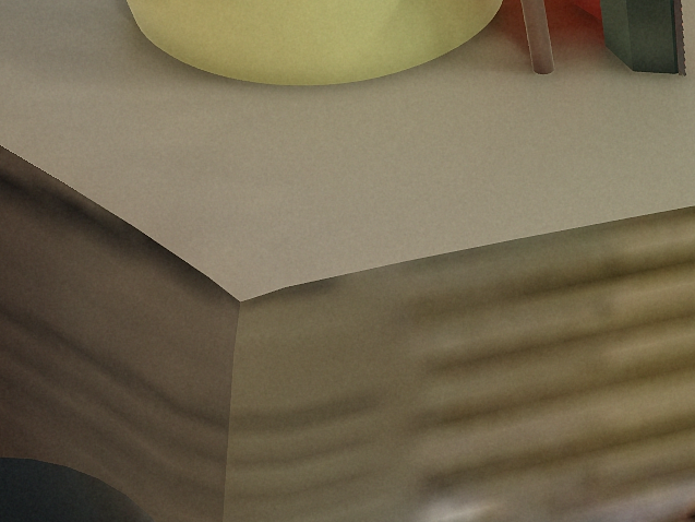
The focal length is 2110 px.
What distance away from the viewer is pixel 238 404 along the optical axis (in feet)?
1.45

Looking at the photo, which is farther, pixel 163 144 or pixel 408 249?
pixel 163 144

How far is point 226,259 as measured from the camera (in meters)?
0.45

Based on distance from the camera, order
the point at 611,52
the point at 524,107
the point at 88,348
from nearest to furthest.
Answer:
the point at 88,348, the point at 524,107, the point at 611,52

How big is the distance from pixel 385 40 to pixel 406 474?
0.425ft

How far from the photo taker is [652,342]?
1.596 feet

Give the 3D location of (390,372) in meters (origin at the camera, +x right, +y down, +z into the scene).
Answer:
(0.009, 0.024, 0.456)

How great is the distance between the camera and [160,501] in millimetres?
459

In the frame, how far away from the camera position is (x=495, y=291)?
46.5 centimetres

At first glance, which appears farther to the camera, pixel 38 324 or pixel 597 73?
pixel 597 73

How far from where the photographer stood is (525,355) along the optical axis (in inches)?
18.56

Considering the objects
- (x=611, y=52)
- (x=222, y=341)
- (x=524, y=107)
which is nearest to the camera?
(x=222, y=341)

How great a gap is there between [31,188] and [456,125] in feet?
0.34

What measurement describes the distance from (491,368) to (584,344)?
0.080ft

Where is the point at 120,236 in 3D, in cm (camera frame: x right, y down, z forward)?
(-5.1, -0.5, 47.1)

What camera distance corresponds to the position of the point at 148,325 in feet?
1.50

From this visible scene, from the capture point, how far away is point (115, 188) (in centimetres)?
48.3

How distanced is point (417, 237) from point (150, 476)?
7.9 centimetres

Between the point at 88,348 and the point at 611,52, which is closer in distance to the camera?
the point at 88,348

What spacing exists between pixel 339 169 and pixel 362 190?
0.043 ft

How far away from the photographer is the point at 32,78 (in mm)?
538

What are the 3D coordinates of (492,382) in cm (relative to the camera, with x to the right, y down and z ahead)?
(3.2, 2.7, 46.9)

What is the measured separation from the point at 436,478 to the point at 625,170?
0.284 feet
